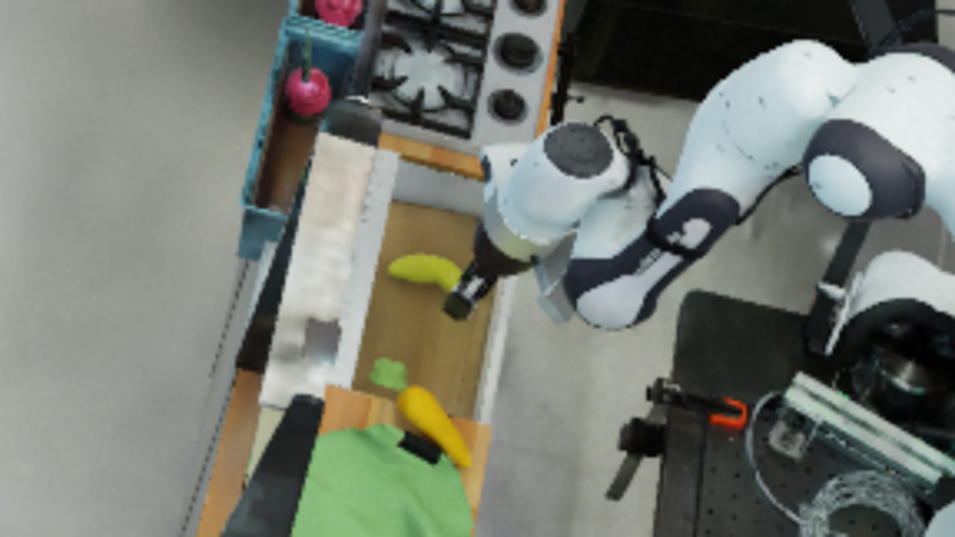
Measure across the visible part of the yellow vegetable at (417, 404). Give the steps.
True span ≈ 15.4 cm
Edges: (375, 361), (470, 457)
Apparent span = √((470 − 375)² + (457 − 361)²) = 135 px
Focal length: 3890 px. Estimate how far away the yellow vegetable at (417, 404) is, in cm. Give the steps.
Depth = focal length × true span / apparent span = 3890 × 15.4 / 135 = 443.7 cm
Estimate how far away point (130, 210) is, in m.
5.042
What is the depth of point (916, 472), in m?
4.105
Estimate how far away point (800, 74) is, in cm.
377.6
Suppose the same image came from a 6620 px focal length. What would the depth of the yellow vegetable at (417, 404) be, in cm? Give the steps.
Depth = focal length × true span / apparent span = 6620 × 15.4 / 135 = 755.2 cm
